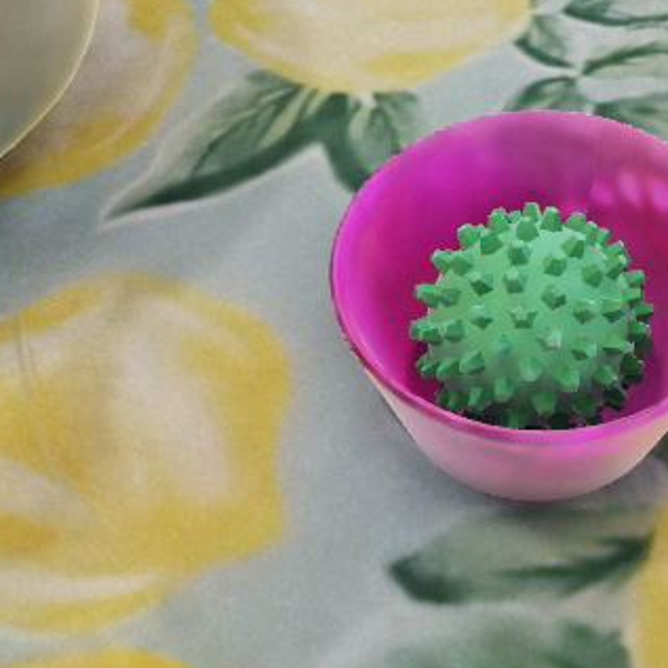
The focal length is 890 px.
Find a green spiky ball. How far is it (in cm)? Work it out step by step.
Pixel: (506, 363)
Edges: (428, 310), (648, 325)
Apparent span = √((648 - 428)² + (325 - 310)²) = 221 px
True span ≈ 3.2 cm
Depth = focal length · true span / apparent span = 890 · 3.2 / 221 = 12.9 cm
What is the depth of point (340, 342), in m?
0.16
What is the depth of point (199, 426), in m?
0.15
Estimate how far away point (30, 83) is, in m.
0.17
